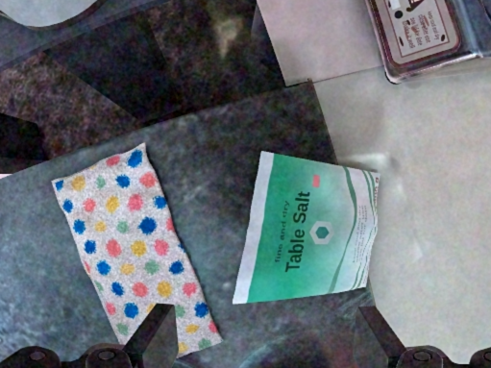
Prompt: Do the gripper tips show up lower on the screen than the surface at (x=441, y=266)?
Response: yes

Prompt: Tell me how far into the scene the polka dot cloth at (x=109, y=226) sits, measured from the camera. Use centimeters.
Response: 29.6

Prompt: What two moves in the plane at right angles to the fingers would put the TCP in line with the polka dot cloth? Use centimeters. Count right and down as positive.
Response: (-14.2, -0.3)

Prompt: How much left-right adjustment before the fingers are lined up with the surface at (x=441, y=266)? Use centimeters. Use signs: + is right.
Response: 19.4

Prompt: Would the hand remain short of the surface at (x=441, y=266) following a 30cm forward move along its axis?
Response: no

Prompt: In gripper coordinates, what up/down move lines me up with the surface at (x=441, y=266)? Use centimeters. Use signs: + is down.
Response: 5.7

